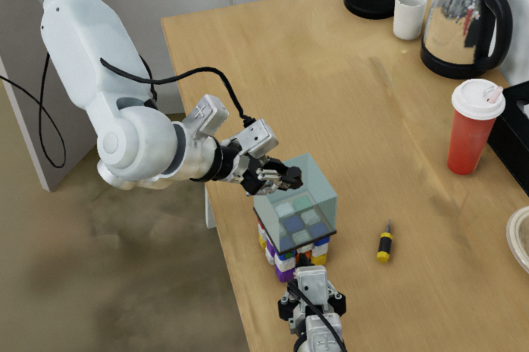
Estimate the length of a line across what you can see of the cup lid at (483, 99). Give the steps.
Physical span ≈ 9.1 cm
Edge pixels: (451, 99), (504, 99)
Apparent span = 504 - 451 = 53 px
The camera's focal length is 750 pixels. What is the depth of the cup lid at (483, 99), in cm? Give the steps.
Distance = focal length * physical span / apparent span = 750 * 9.1 / 53 = 128.8 cm
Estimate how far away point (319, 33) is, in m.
1.74
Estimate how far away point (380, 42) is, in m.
1.71
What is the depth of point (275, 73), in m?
1.64
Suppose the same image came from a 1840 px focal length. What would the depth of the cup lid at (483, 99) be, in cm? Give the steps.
Distance = focal length * physical span / apparent span = 1840 * 9.1 / 53 = 315.9 cm
